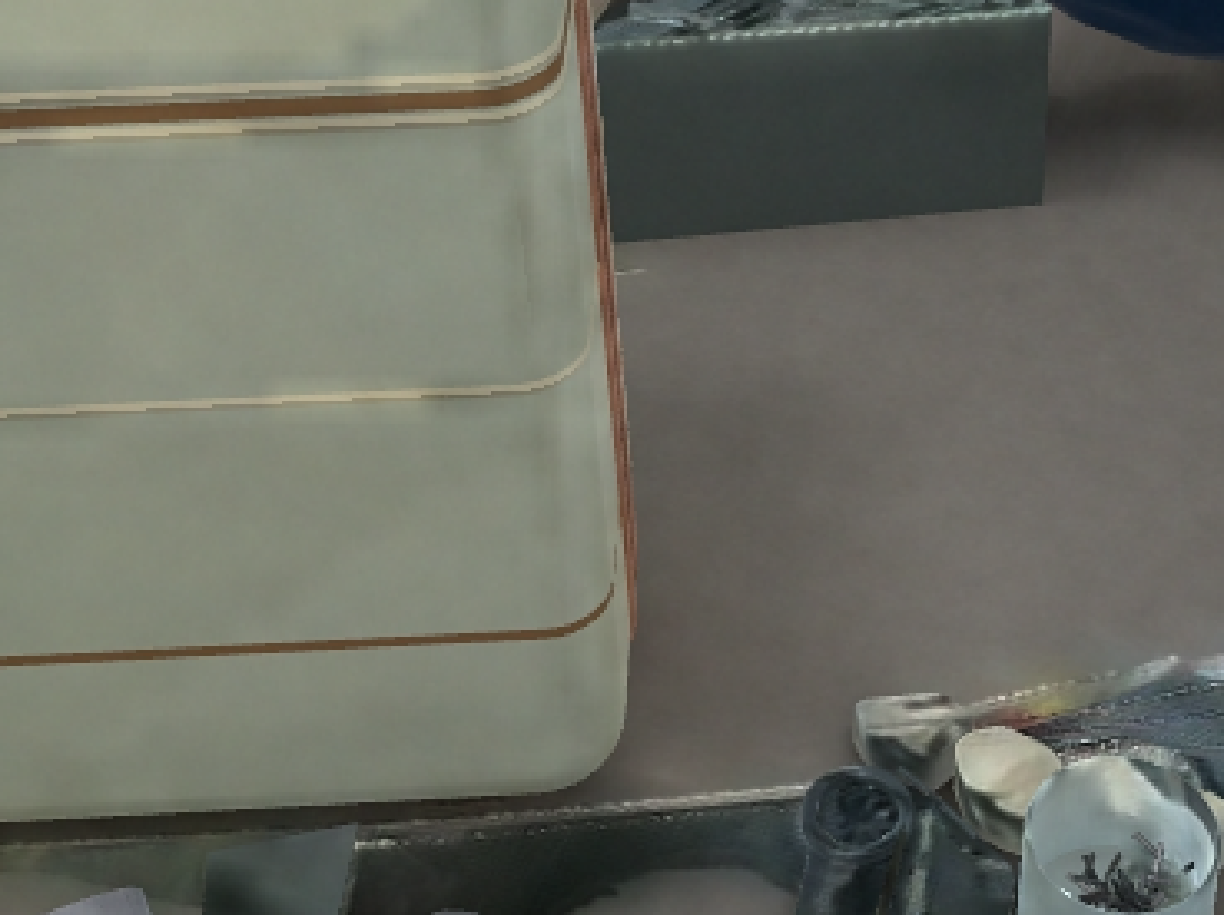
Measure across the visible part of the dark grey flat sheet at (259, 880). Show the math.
Physical size ≈ 6.5 cm
Edges: (205, 880), (348, 880)
Size in pixels = 348 − 205 = 143 px
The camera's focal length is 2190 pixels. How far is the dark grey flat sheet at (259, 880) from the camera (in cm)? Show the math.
Distance = focal length × physical size / size in pixels = 2190 × 6.5 / 143 = 99.5 cm
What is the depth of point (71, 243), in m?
0.828
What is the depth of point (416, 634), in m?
0.951
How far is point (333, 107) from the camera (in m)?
0.801
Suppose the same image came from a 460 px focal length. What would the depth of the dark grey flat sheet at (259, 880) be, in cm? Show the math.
Distance = focal length × physical size / size in pixels = 460 × 6.5 / 143 = 20.9 cm
